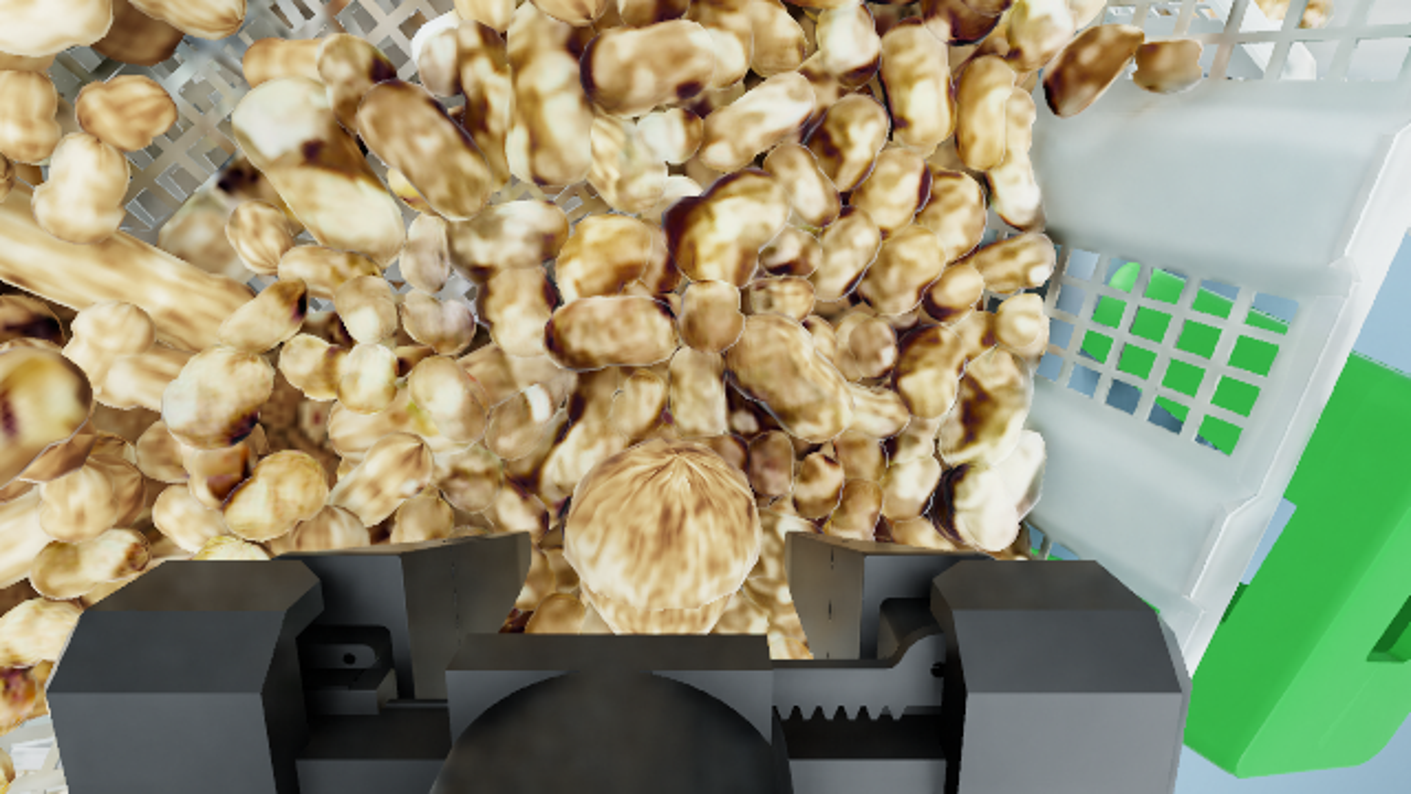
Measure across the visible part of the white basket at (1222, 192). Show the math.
Actual size ≈ 20.8 cm
Opposite edges: (1208, 641), (1222, 33)
Size in pixels = √((1222 - 1208)² + (641 - 33)²) = 608 px
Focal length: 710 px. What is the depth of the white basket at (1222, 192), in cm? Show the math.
Depth = focal length × actual size / size in pixels = 710 × 20.8 / 608 = 24.3 cm
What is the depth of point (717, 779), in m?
0.090
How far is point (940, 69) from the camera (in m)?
0.266
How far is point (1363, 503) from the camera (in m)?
0.475
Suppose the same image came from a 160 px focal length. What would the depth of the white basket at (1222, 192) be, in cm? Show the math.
Depth = focal length × actual size / size in pixels = 160 × 20.8 / 608 = 5.5 cm
